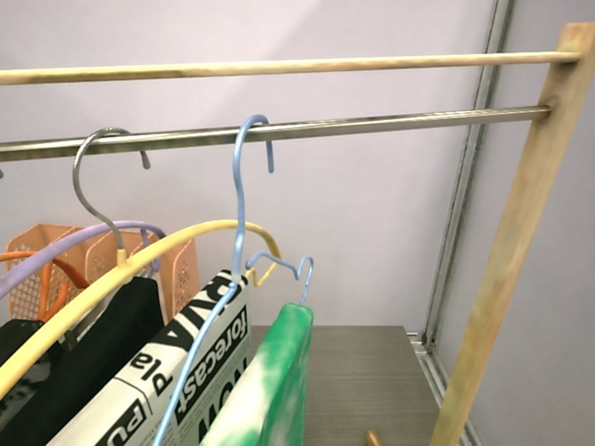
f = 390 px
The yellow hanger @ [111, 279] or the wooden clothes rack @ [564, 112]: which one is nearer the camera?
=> The yellow hanger, I think.
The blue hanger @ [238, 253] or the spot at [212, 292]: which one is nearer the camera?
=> The blue hanger @ [238, 253], I think.
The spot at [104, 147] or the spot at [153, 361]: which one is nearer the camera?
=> The spot at [104, 147], I think.
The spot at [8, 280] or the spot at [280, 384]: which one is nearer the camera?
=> The spot at [8, 280], I think.
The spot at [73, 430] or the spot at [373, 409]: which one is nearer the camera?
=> The spot at [73, 430], I think.
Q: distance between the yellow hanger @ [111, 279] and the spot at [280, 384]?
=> roughly 16.0 cm
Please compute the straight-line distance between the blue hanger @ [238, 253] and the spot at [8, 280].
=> About 13.1 cm apart.
